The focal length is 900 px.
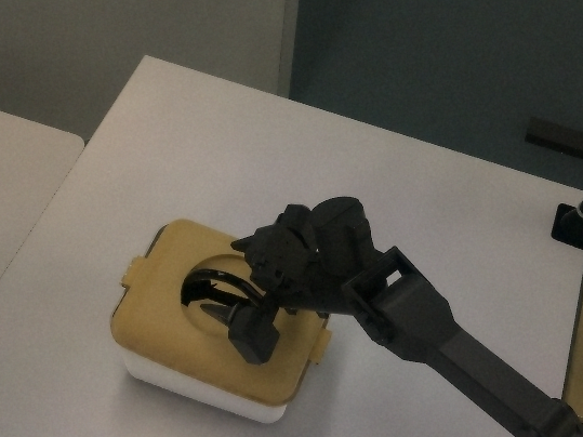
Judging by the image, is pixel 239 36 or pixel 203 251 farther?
pixel 239 36

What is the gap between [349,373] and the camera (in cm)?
123.7

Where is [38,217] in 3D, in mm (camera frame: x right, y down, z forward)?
(-375, -1, 1349)

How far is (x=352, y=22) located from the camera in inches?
109.18

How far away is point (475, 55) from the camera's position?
2730 mm

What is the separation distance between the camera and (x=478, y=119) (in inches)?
101.41

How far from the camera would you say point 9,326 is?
124.2 cm

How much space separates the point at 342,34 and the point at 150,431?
181.0cm

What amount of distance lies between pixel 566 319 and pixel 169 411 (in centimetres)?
58.9

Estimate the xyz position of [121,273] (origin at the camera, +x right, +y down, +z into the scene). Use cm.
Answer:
(-24.4, 7.9, 130.4)

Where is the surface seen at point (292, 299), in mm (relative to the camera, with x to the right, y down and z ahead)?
(1, 88, 979)

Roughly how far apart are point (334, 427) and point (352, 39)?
5.737 feet

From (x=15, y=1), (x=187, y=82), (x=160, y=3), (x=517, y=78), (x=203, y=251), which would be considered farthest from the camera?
(x=517, y=78)

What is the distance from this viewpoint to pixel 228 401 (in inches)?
45.39

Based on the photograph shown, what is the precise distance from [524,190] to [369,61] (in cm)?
130.9

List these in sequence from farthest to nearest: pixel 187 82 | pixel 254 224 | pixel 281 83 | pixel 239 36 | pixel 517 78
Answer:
1. pixel 517 78
2. pixel 281 83
3. pixel 239 36
4. pixel 187 82
5. pixel 254 224

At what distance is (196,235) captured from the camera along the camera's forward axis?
1.132 m

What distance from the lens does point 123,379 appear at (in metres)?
1.209

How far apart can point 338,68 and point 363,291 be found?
182.0 centimetres

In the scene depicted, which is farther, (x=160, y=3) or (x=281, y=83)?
(x=281, y=83)

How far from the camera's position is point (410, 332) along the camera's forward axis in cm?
86.9

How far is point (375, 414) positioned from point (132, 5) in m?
1.181

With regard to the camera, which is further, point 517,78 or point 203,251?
point 517,78
